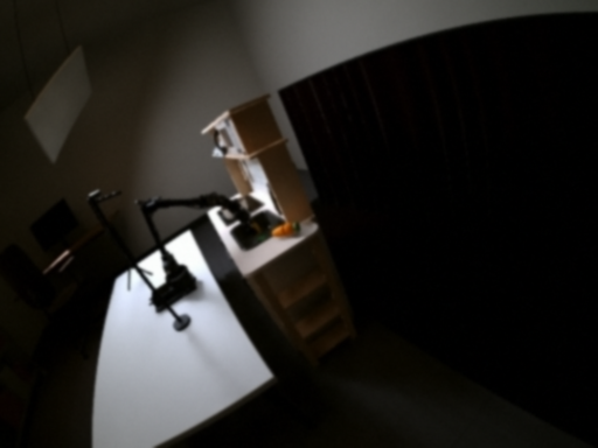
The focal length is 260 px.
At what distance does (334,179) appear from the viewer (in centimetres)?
193.9

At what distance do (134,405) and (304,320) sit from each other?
2.206ft

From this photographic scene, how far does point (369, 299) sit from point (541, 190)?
0.927 meters

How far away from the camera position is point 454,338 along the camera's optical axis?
0.784 meters

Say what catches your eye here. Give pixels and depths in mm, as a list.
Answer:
- orange carrot (290, 231): 755 mm
- microwave door (221, 131): 851 mm

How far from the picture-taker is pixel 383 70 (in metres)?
1.082

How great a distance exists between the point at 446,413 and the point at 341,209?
1.630 metres

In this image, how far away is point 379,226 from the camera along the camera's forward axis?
1622mm

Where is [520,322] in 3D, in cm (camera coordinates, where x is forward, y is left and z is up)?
(67.8, -85.0, -37.9)

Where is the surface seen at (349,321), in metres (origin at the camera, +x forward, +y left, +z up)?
(0.950, -0.200, -0.383)

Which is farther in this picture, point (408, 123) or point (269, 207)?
point (408, 123)

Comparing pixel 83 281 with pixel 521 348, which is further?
pixel 83 281

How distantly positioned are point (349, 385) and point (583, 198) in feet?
3.760

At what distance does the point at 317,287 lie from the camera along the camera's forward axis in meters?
0.823

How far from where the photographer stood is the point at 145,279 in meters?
0.674

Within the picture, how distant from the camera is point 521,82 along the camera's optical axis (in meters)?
0.563

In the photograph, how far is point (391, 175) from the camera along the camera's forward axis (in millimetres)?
1496

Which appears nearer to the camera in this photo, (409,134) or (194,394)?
(194,394)
